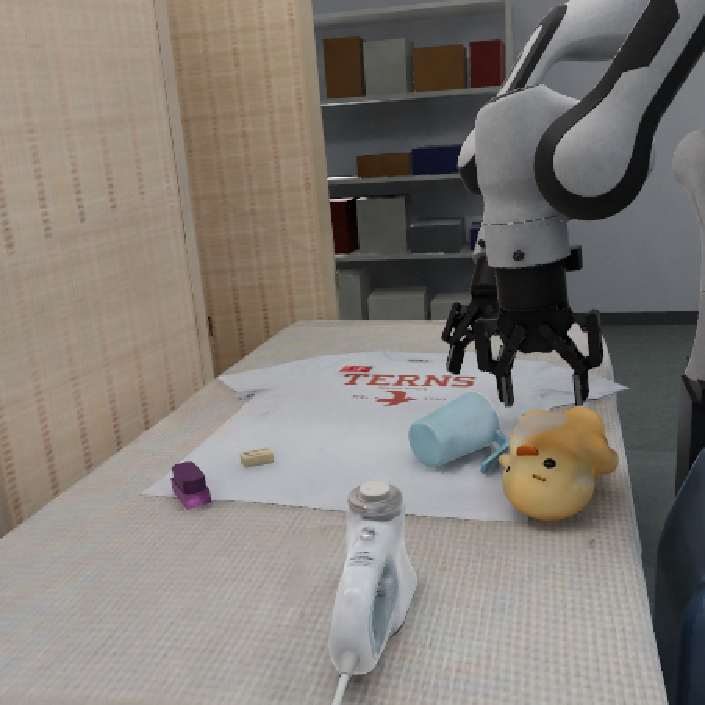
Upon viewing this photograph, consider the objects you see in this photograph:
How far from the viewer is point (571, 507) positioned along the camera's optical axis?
2.813 ft

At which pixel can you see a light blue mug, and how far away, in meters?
(460, 422), 1.030 meters

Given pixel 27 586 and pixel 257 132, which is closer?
pixel 27 586

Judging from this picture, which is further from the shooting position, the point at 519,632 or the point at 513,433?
the point at 513,433

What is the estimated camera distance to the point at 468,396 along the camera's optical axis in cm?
107.1

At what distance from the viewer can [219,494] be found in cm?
100.3

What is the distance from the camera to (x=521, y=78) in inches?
39.10

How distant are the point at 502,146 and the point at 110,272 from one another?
2.568ft

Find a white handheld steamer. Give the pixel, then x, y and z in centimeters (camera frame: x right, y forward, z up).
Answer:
[371, 535], at (1.6, 69.6, -16.1)

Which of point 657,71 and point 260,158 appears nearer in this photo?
point 657,71

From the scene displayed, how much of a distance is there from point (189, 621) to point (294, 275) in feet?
4.230

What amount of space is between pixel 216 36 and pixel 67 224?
771 mm

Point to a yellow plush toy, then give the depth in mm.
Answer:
(552, 466), 860 mm

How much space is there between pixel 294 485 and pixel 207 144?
112.2 cm

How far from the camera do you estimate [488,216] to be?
32.98 inches

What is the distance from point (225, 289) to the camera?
197.4 cm

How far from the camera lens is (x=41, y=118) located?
1.200 meters

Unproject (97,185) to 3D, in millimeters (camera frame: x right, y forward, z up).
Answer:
(-419, 1303, 275)

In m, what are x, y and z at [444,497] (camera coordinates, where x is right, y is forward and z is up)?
(0.111, 0.952, -0.175)

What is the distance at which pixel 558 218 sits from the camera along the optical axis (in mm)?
820

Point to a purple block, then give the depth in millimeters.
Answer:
(191, 486), 966 millimeters
